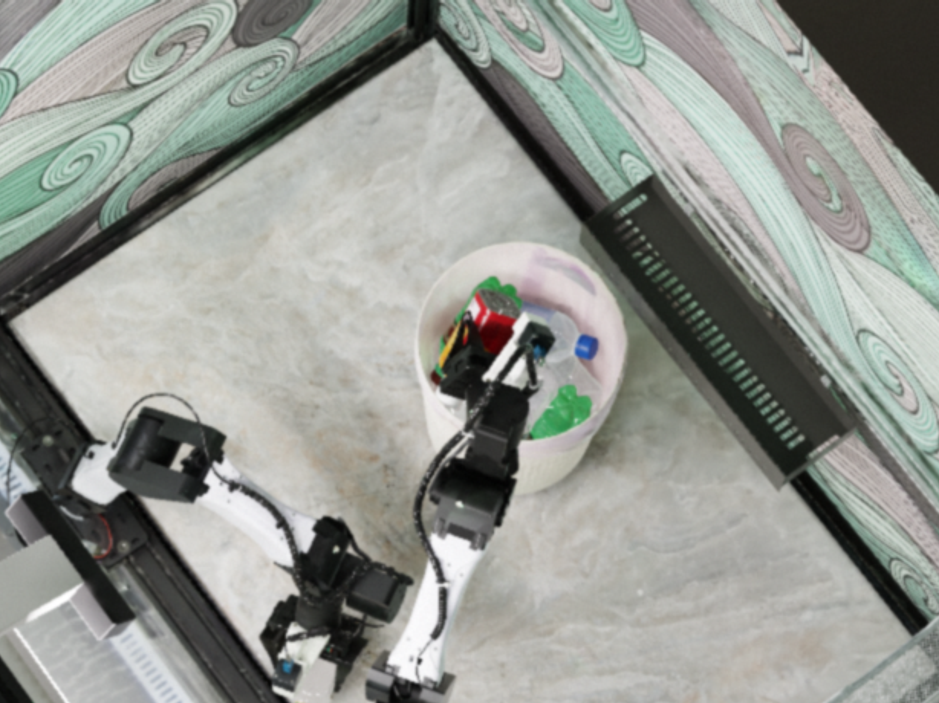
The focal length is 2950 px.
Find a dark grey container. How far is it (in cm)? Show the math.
Pixel: (659, 222)
Edge pixels: (676, 361), (755, 299)
Size in the image = sqrt((755 - 676)^2 + (361 - 299)^2) = 100 px
Real size: about 12.1 cm
Distance = focal length * real size / size in the image = 2950 * 12.1 / 100 = 356.9 cm
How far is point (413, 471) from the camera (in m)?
3.871
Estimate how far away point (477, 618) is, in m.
3.822
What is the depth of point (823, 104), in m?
3.097
